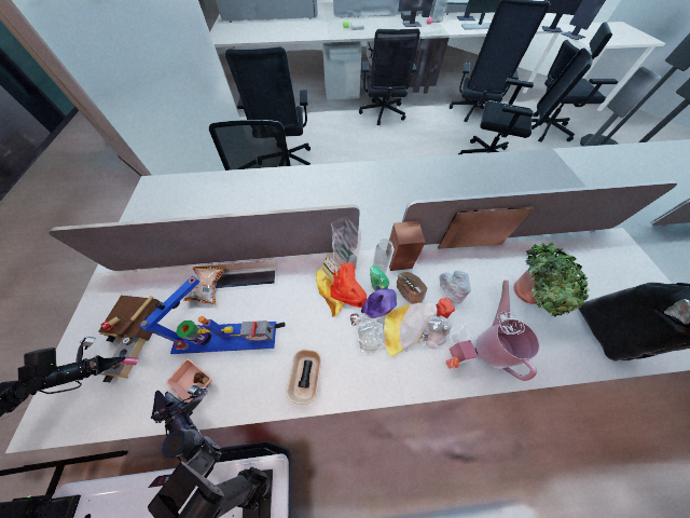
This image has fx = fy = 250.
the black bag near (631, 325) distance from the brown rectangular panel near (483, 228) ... 61 centimetres
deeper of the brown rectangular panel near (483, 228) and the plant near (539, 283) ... The brown rectangular panel
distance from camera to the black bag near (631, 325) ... 91 centimetres
